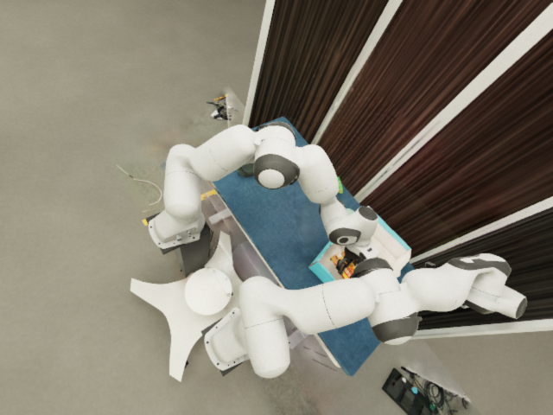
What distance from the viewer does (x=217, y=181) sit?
131.0 centimetres

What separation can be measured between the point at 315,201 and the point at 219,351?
0.600 metres

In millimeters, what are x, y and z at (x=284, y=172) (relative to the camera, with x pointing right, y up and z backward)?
(20, 87, -693)

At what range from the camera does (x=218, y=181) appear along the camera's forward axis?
4.302 ft

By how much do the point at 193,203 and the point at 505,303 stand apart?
38.77 inches

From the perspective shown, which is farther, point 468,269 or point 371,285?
point 468,269

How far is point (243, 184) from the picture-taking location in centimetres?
133.7

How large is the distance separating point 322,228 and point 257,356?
2.448 feet

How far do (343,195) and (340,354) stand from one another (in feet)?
2.422

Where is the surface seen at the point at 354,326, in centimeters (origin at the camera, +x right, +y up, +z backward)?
(32.6, -49.5, -116.1)

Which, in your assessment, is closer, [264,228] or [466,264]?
[466,264]

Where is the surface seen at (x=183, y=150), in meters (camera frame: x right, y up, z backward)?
(-0.286, 0.174, -0.858)

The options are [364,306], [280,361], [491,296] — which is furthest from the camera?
[491,296]

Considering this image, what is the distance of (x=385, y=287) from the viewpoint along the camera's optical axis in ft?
2.294

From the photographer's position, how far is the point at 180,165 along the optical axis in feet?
2.780

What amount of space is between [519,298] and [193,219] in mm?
1094

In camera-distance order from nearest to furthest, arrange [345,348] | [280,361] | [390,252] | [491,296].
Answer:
[280,361], [491,296], [345,348], [390,252]

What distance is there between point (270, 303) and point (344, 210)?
46.3 cm

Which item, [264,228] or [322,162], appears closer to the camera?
[322,162]

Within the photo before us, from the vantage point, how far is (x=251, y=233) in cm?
123.7

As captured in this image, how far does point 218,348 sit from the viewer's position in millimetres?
944

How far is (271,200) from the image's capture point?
4.383 ft

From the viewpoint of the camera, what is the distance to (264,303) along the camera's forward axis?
28.31 inches
